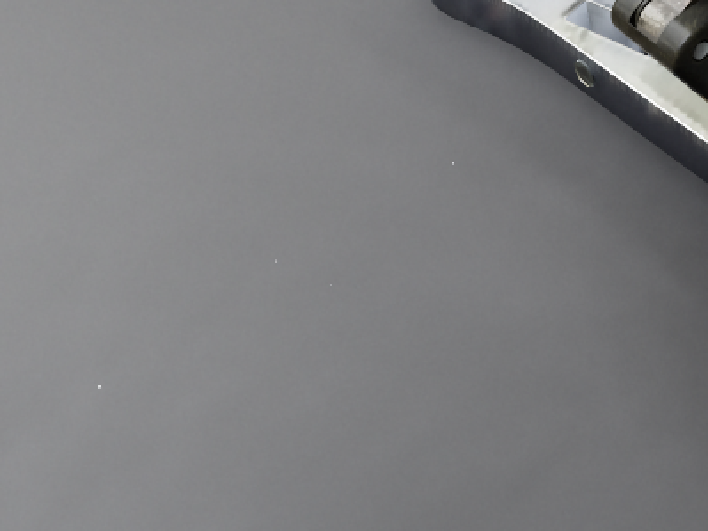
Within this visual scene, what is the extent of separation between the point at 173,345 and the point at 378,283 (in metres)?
0.064

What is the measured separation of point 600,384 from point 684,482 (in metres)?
0.043

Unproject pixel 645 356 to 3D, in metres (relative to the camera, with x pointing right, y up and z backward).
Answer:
(0.082, -0.025, -0.656)

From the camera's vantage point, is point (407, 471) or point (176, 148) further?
point (176, 148)

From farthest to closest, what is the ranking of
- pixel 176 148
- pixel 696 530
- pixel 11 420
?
pixel 176 148, pixel 11 420, pixel 696 530

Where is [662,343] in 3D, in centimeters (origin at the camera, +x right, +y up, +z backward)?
(8.7, -2.2, -65.7)

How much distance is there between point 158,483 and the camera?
2.170ft

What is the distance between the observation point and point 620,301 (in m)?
0.672

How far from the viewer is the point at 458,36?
0.766 m

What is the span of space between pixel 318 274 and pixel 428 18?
0.115 metres

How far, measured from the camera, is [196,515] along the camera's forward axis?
651 millimetres

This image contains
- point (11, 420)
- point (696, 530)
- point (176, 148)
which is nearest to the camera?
point (696, 530)

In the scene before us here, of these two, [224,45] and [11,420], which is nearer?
[11,420]

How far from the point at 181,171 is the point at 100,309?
0.060 metres

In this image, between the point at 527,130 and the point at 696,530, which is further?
the point at 527,130

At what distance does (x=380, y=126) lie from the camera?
29.28 inches

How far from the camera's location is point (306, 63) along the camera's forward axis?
2.534ft

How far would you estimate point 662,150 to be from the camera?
2.325 feet

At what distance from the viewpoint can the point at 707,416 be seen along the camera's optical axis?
636 millimetres

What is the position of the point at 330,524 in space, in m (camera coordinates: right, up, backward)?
(-0.006, -0.070, -0.638)

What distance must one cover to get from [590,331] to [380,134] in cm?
11.3

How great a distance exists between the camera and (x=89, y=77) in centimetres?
79.1
